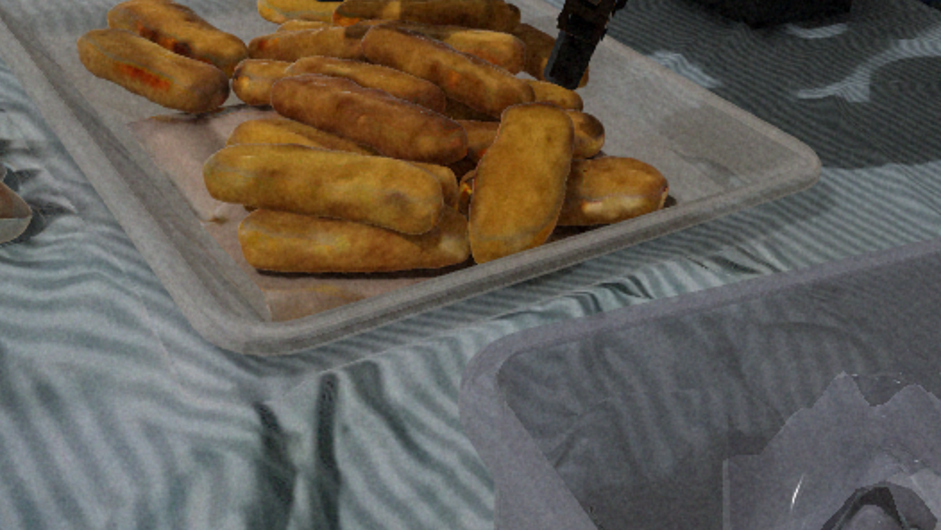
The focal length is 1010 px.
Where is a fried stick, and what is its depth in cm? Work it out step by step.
Position in the image: (249, 172)
Edges: (204, 163), (443, 203)
Size in the image = √((443 − 204)² + (203 − 163)²) = 242 px
Actual size ≈ 11.9 cm
Depth = focal length × actual size ÷ size in the image = 1010 × 11.9 ÷ 242 = 49.7 cm
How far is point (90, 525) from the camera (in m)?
0.35
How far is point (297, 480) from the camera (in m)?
0.37
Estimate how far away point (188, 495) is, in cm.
36.3
